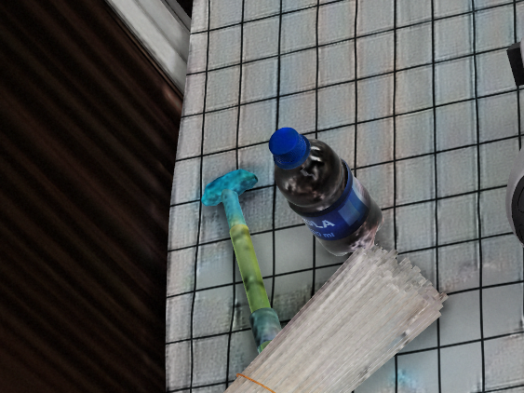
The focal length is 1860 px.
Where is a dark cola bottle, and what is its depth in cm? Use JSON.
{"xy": [323, 181], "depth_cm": 146.9}
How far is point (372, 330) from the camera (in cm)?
147.9
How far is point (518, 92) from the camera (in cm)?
159.0
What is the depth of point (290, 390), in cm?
145.2
